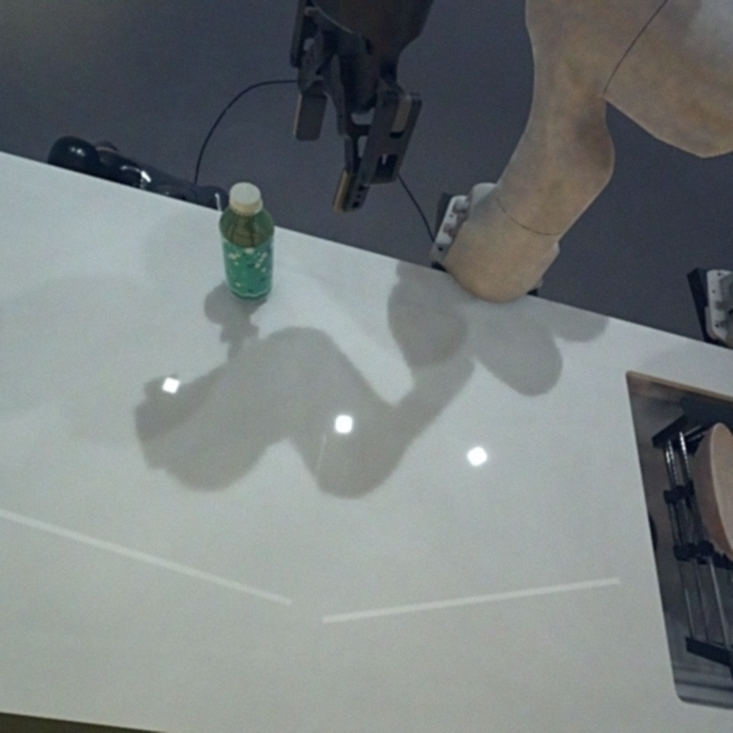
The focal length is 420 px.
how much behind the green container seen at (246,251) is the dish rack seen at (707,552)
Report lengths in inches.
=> 4.7 in
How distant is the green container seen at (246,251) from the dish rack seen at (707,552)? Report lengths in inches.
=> 27.9 in
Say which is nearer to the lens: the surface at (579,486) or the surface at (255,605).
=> the surface at (255,605)
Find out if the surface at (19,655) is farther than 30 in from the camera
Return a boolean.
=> false
